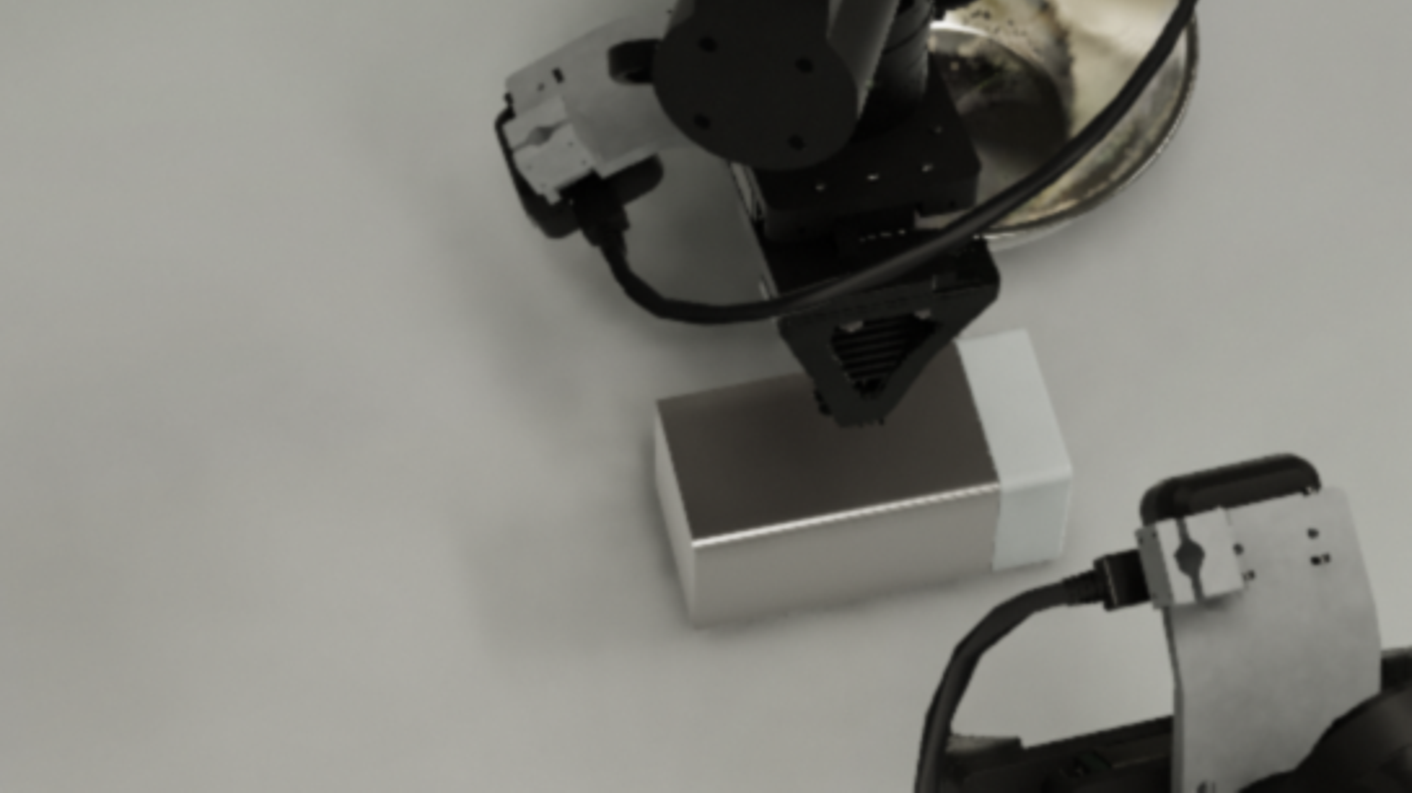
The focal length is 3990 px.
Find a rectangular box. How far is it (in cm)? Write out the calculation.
Position in the image: (1003, 415)
Opposite edges: (1000, 329), (1038, 562)
Apparent size = √((1038 − 1000)² + (562 − 329)²) = 236 px
Real size ≈ 8.0 cm
Depth = focal length × real size / apparent size = 3990 × 8.0 / 236 = 135.3 cm
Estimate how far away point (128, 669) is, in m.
1.32
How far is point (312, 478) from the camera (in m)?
1.36
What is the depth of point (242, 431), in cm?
137.0
